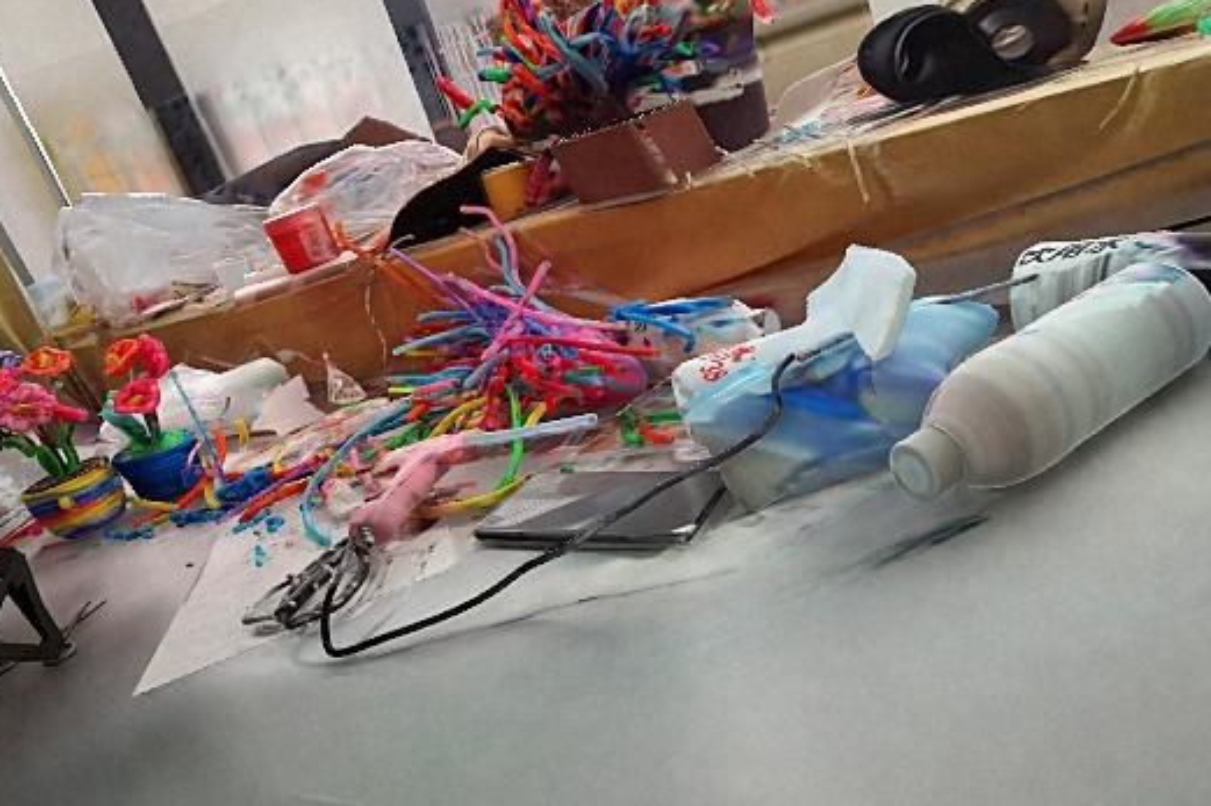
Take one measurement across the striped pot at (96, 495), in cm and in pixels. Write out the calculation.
True size: about 18.1 cm
Edges: (9, 351), (84, 536)
Size in the image = sqrt((84 - 9)^2 + (536 - 351)^2) = 200 px
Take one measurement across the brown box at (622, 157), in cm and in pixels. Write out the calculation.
True size: about 13.2 cm
Edges: (564, 175), (707, 132)
Size in the image = sqrt((707 - 564)^2 + (175 - 132)^2) = 149 px
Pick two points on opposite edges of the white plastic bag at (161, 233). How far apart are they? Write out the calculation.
True size: about 15.8 cm
Edges: (161, 192), (161, 308)
Size in the image = 308 - 192 = 116 px
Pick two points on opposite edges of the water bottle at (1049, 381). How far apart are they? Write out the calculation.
True size: about 6.0 cm
Edges: (1018, 329), (1085, 440)
Size in the image = sqrt((1085 - 1018)^2 + (440 - 329)^2) = 130 px
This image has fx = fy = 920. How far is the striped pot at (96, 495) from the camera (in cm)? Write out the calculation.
Depth = focal length * true size / size in the image = 920 * 18.1 / 200 = 83.3 cm
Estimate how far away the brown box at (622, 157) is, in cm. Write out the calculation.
Depth = focal length * true size / size in the image = 920 * 13.2 / 149 = 81.5 cm
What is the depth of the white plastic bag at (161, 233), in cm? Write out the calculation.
Depth = focal length * true size / size in the image = 920 * 15.8 / 116 = 125.3 cm
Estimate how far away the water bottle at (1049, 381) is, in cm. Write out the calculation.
Depth = focal length * true size / size in the image = 920 * 6.0 / 130 = 42.5 cm
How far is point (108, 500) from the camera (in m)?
0.797
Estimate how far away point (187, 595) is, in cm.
61.5
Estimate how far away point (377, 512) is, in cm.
56.0
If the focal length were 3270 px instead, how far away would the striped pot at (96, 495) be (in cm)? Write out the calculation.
Depth = focal length * true size / size in the image = 3270 * 18.1 / 200 = 295.9 cm
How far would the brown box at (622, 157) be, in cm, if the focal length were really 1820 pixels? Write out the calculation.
Depth = focal length * true size / size in the image = 1820 * 13.2 / 149 = 161.2 cm
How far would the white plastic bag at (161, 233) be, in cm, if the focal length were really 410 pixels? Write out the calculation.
Depth = focal length * true size / size in the image = 410 * 15.8 / 116 = 55.8 cm
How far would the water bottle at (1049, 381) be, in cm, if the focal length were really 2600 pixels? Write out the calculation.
Depth = focal length * true size / size in the image = 2600 * 6.0 / 130 = 120.0 cm
